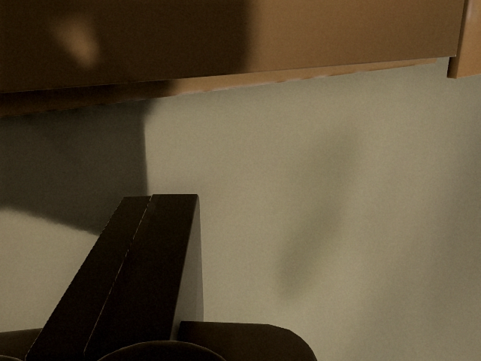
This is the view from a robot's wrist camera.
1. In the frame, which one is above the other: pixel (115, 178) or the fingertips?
Pixel (115, 178)
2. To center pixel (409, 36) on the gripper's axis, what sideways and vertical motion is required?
4.6 cm to the right, 3.0 cm up
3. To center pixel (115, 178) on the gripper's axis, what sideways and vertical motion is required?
1.2 cm to the left, 0.6 cm up
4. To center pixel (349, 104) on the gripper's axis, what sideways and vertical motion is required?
4.1 cm to the right, 1.1 cm up
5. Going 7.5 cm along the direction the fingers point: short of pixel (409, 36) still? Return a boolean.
False
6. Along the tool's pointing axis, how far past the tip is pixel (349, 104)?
Roughly 6.7 cm
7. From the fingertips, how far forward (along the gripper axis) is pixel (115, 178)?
Roughly 1.8 cm
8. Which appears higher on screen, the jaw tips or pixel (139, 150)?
Pixel (139, 150)
